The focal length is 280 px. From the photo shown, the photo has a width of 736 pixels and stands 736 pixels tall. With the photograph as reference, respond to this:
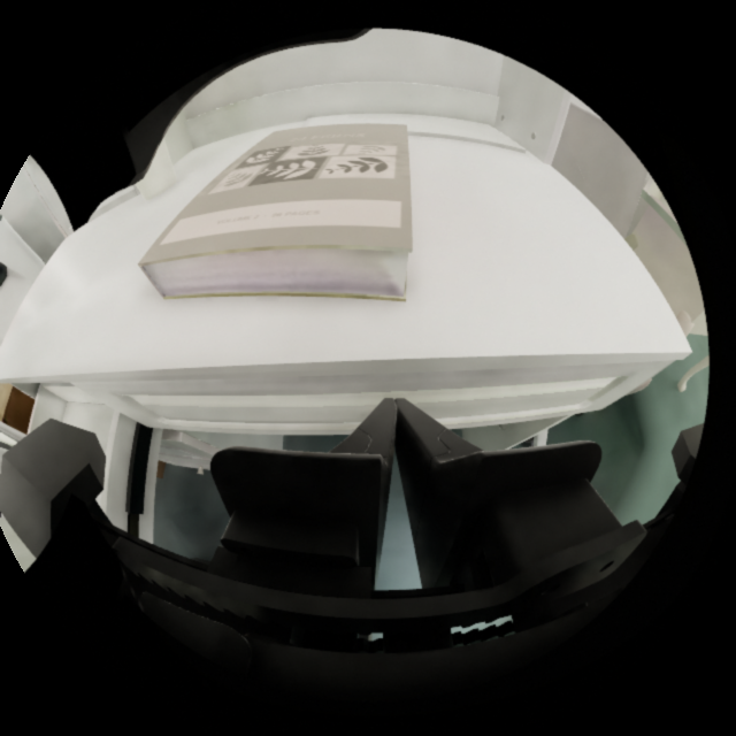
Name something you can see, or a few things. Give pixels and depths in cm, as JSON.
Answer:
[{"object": "grey hardcover book", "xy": [353, 178], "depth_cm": 15.5}]

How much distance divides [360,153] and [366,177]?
0.058 metres

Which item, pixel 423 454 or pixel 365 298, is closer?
pixel 423 454

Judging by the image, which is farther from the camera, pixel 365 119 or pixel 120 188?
pixel 365 119

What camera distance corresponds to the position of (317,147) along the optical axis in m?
0.196

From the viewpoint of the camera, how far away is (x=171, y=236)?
13.7cm

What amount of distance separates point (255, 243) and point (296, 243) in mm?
23

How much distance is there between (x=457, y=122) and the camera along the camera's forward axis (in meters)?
0.371

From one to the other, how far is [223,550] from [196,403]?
196mm

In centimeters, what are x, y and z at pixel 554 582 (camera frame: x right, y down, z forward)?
(2.5, 2.9, 2.3)

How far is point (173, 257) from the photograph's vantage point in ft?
0.410

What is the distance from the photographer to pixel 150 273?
5.40 inches

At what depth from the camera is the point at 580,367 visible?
0.158 meters

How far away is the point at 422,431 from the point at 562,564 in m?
0.054

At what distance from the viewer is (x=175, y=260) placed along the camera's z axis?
0.423 ft

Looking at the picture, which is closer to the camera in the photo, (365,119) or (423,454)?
(423,454)

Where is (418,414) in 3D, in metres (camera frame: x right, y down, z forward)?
(0.017, 0.015, 0.089)

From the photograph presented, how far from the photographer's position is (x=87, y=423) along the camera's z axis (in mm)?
314
